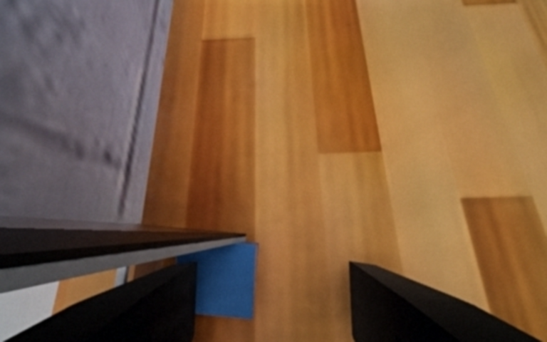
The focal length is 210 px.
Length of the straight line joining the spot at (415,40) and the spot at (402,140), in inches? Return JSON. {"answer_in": 2.5}
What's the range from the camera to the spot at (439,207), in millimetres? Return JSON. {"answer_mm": 91}
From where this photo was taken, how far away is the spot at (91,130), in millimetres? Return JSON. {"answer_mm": 71}
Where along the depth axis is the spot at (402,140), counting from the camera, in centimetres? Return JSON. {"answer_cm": 10.0}
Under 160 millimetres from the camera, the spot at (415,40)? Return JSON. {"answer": true}
